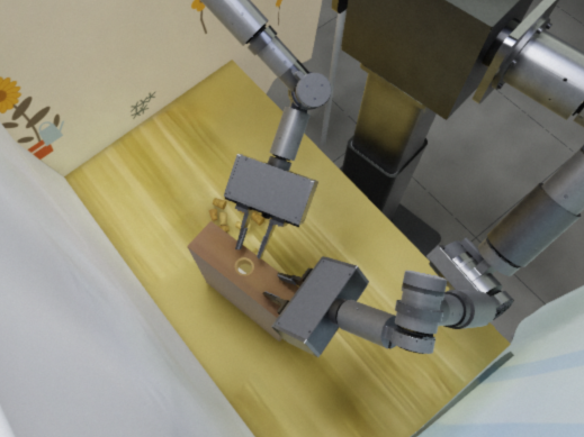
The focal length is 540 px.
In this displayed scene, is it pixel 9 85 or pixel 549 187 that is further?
pixel 9 85

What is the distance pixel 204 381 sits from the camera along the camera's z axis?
43.58 inches

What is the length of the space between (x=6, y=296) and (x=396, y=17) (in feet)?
2.70

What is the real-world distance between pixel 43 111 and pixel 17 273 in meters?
0.77

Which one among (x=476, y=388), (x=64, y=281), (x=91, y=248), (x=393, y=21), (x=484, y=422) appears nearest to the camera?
(x=64, y=281)

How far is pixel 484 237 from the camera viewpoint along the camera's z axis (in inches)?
84.33

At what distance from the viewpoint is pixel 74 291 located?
2.320 ft

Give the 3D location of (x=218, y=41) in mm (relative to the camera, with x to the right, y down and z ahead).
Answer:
(-198, -480, 1421)

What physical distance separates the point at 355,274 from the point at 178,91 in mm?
849

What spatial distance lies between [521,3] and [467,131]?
148.1 centimetres

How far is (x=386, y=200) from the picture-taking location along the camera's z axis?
60.17 inches

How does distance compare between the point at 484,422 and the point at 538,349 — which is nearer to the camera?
the point at 484,422

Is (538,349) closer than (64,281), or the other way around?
(64,281)

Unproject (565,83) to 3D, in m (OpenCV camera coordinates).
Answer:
(0.437, -0.218, 0.886)

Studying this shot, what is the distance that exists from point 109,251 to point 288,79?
0.61 meters

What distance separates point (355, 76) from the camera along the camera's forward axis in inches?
96.24

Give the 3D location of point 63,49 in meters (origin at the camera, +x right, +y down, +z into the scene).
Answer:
(-0.460, -0.340, 1.041)

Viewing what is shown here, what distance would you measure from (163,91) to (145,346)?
2.459ft

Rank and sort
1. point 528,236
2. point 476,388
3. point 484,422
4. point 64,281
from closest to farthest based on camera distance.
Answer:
1. point 64,281
2. point 484,422
3. point 528,236
4. point 476,388

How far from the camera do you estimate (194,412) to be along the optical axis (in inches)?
33.64

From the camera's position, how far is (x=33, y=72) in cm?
102.7

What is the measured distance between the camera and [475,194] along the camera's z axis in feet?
7.27

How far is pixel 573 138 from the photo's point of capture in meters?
2.33
